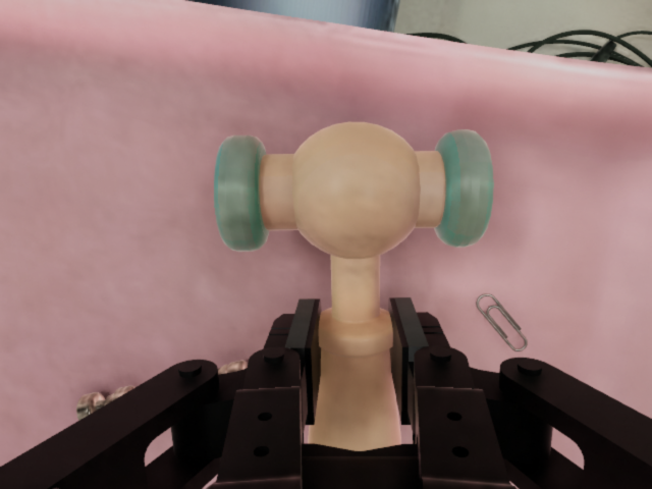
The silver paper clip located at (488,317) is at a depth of 18.7 centimetres.
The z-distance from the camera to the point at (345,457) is 8.2 centimetres.
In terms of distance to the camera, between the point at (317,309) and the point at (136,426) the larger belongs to the point at (317,309).
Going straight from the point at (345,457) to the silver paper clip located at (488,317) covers 12.1 centimetres.
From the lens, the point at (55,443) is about 8.6 centimetres away.
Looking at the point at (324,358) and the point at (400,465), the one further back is the point at (324,358).
